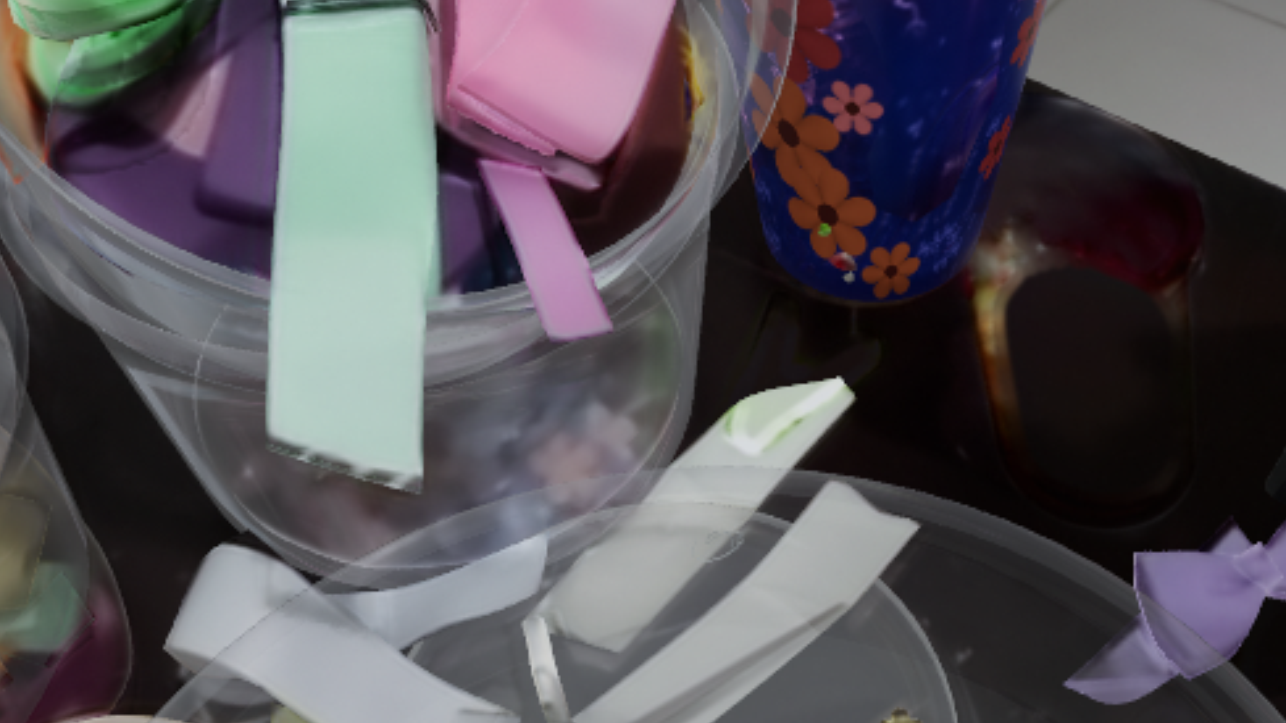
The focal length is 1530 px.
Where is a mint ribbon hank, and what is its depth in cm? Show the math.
Location: (361, 111)
Endpoints: (279, 161), (436, 161)
Apparent size = 436 - 279 = 157 px
Actual size ≈ 2.5 cm
Distance from the camera = focal length * actual size / apparent size = 1530 * 2.5 / 157 = 24.4 cm
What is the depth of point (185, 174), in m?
0.267
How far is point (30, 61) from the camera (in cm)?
26.3
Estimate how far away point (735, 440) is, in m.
0.373
